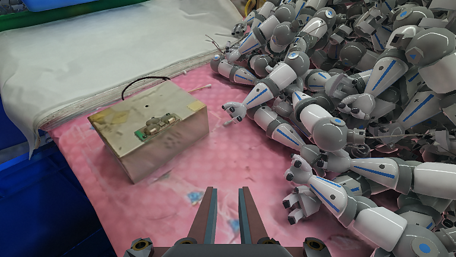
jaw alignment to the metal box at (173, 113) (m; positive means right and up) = [-0.07, 0.06]
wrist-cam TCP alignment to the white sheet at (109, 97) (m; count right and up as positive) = [-0.21, 0.08]
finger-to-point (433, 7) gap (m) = 0.27
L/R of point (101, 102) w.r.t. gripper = left
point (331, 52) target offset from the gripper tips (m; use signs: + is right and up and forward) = [0.19, 0.16, 0.25]
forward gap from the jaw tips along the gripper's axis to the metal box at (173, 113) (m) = 0.12
